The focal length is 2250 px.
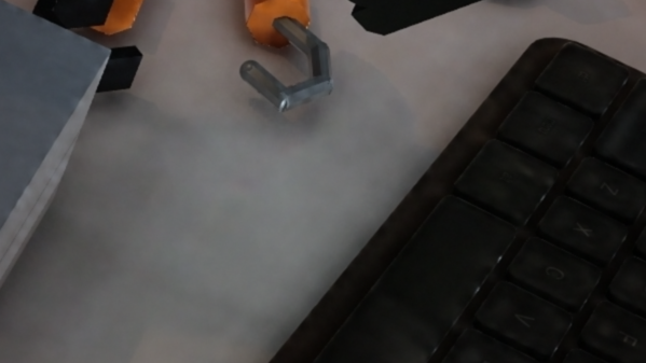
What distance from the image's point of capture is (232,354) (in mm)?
410

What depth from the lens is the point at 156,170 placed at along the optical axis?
444 mm

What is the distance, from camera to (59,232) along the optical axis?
0.418 m

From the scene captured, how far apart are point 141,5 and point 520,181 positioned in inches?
3.57

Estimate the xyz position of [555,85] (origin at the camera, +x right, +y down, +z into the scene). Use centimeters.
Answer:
(5.2, -2.2, 50.4)

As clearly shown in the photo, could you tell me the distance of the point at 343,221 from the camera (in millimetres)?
454

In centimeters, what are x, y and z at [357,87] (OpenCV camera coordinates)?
(0.8, -2.1, 49.3)

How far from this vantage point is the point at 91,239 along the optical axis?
420 mm

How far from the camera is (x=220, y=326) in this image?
415mm

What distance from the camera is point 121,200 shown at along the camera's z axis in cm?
43.2

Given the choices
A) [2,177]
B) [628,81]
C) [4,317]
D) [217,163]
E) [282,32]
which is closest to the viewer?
[2,177]

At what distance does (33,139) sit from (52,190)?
3.9 cm

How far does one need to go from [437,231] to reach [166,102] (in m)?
0.063

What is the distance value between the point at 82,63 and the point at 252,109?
3.19 inches

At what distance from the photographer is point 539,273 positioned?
1.457 feet

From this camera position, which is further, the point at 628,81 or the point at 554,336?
the point at 628,81

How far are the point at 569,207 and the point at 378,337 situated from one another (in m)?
0.072

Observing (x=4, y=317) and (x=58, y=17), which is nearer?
(x=4, y=317)

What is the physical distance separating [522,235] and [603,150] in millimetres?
42

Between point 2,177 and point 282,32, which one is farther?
point 282,32

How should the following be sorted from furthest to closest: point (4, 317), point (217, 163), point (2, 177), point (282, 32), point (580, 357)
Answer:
point (282, 32)
point (217, 163)
point (580, 357)
point (4, 317)
point (2, 177)

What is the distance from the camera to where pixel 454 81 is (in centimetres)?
51.0

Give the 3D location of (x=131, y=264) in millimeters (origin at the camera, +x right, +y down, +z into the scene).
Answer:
(-36, 15, 419)
